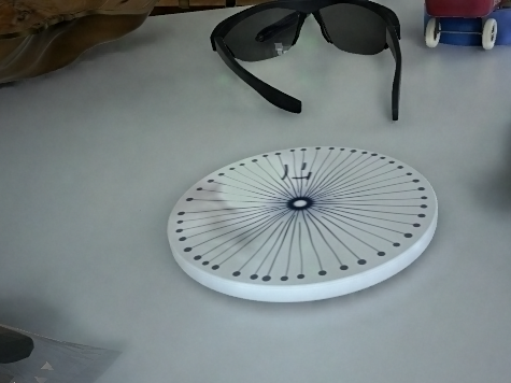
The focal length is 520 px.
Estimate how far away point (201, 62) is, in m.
0.43
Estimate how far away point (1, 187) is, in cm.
25.5
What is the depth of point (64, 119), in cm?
33.4
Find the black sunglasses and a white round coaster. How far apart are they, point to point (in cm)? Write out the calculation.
Black sunglasses: pixel (357, 17), depth ~ 39.5 cm
White round coaster: pixel (281, 216), depth ~ 19.3 cm
Gap in the image plane ~ 15.8 cm
Depth gap = 39.5 - 19.3 = 20.2 cm
Straight-line distance = sqrt(gap in the image plane**2 + depth gap**2) = sqrt(15.8**2 + 20.2**2) = 25.6 cm
